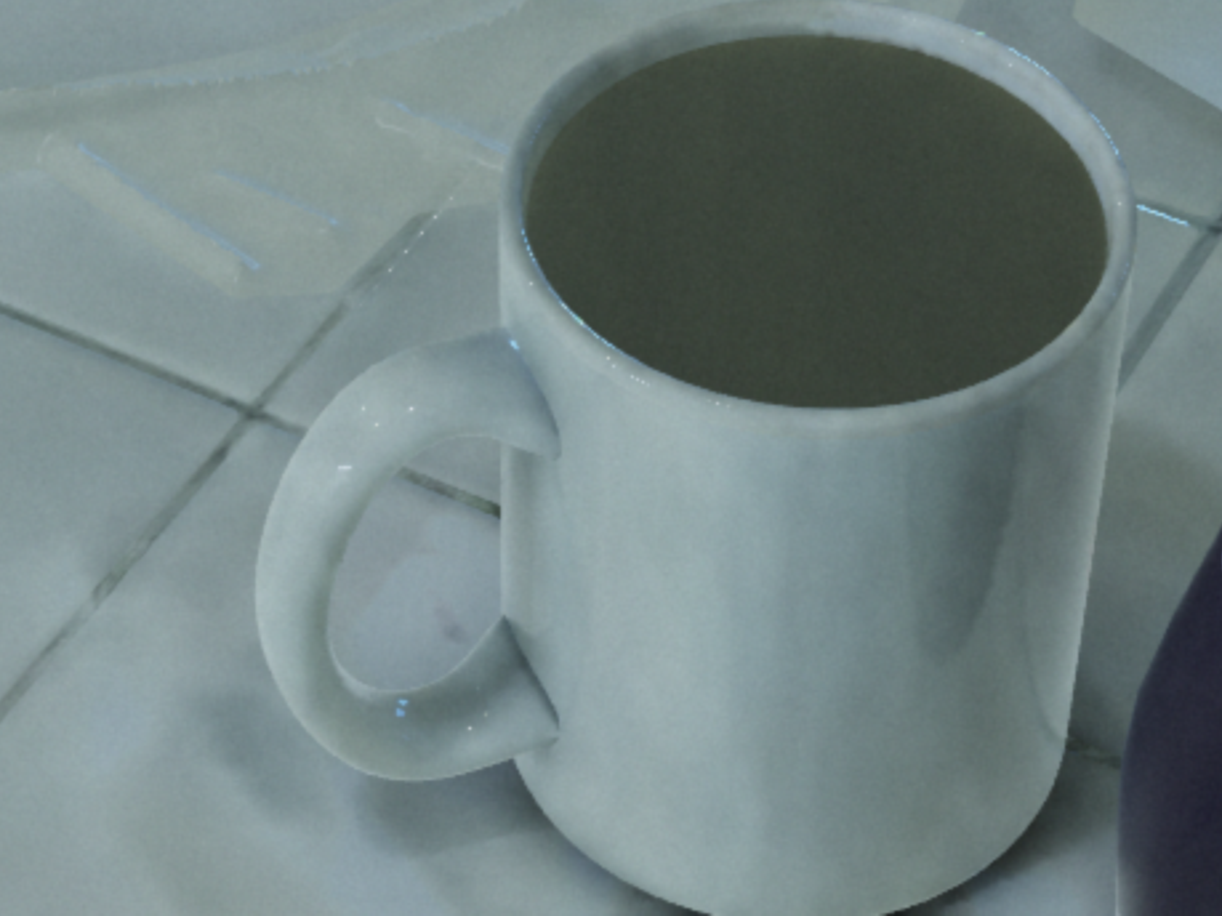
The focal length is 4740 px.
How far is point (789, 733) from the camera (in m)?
0.620
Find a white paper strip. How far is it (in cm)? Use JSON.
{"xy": [254, 195], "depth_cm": 75.4}
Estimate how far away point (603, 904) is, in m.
0.653
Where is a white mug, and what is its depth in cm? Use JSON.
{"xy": [808, 454], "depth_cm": 58.5}
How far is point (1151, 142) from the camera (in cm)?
77.3
